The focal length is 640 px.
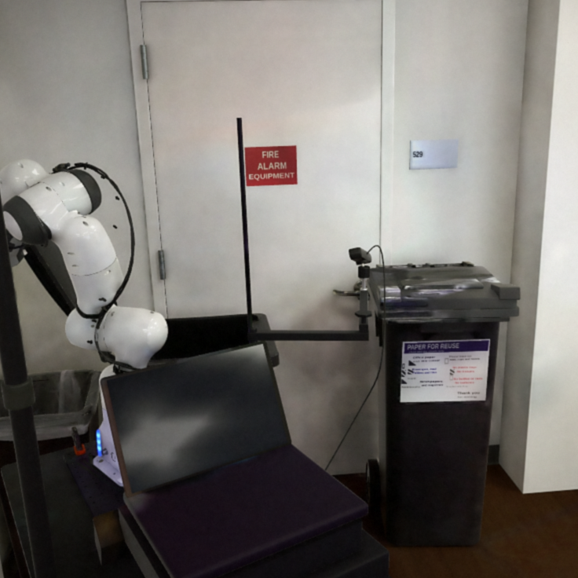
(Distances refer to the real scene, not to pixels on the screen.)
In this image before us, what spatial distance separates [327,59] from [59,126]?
1.070 m

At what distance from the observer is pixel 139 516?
1.163m

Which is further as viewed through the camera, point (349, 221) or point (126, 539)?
point (349, 221)

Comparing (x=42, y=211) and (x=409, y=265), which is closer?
(x=42, y=211)

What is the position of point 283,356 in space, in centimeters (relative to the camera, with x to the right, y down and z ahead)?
(-2.2, 29.8, 279.7)

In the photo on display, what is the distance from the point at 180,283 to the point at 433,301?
1.081 metres

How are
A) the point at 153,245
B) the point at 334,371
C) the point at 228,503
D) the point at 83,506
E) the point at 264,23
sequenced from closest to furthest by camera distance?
the point at 228,503
the point at 83,506
the point at 264,23
the point at 153,245
the point at 334,371

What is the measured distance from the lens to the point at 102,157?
2.508 metres

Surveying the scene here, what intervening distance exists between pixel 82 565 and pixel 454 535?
5.362 ft

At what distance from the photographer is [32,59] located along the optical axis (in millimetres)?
2390

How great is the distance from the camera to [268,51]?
245.4cm

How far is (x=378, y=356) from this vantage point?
100.58 inches

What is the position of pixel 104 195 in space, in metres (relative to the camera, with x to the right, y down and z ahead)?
(-0.737, -0.372, 2.548)

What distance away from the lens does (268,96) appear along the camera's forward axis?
2.499 m

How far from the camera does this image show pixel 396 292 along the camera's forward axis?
2.131 meters

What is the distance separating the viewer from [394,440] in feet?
7.729

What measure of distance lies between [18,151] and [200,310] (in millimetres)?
948
